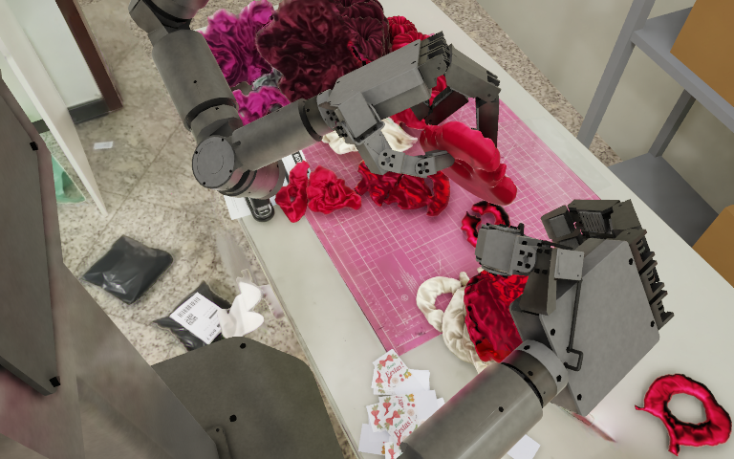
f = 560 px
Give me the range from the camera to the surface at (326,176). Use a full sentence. The surface at (326,176) appears at a camera distance of 939 millimetres.
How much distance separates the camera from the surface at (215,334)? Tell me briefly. The depth at the surface at (215,334) is 1528 millimetres.
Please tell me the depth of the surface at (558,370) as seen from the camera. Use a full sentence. The camera sees the surface at (558,370) at a depth of 393 millimetres.
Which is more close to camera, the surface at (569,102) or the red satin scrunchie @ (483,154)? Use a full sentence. When the surface at (569,102) and the red satin scrunchie @ (483,154) are compared by distance to the camera, the closer is the red satin scrunchie @ (483,154).
